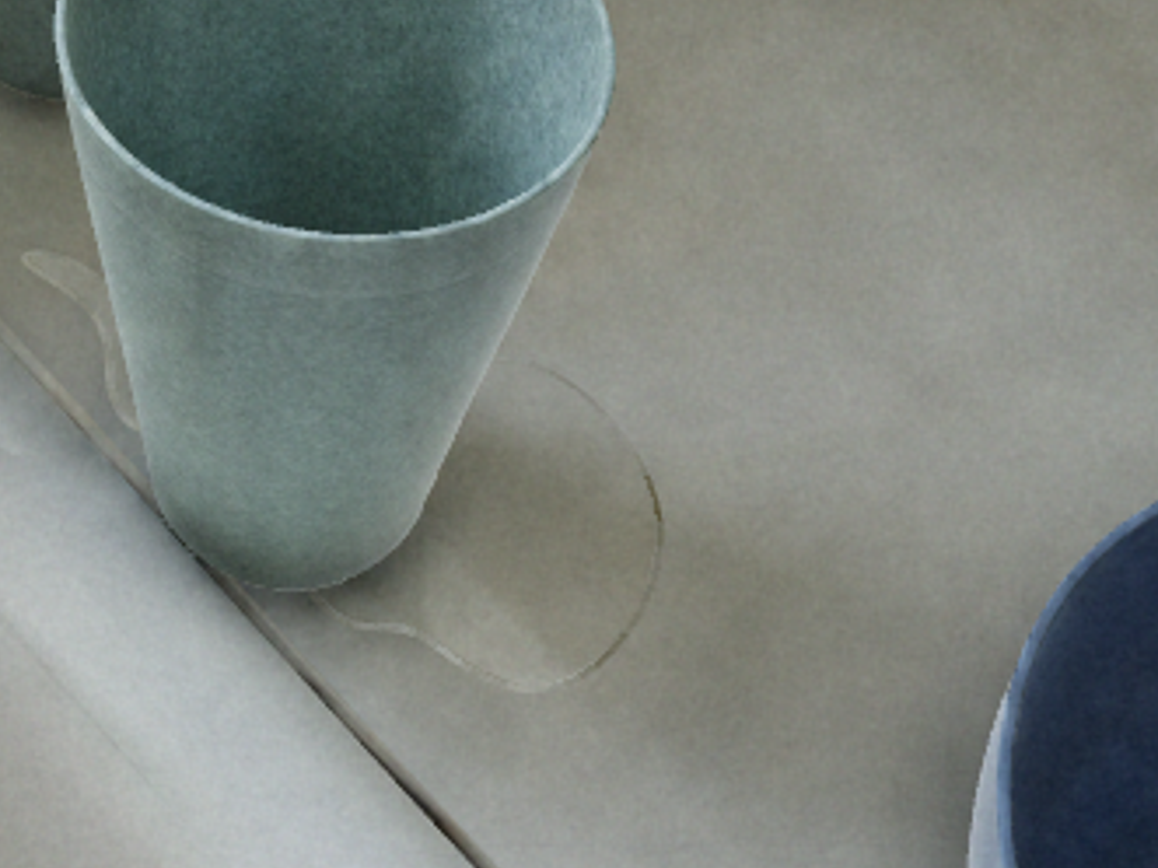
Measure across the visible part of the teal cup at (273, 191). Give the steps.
Actual size ≈ 8.1 cm
Edge pixels: (63, 91), (517, 308)
Size in pixels = √((517 - 63)² + (308 - 91)²) = 503 px
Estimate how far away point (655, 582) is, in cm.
40.9
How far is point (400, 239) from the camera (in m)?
0.288
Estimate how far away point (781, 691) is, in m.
0.397
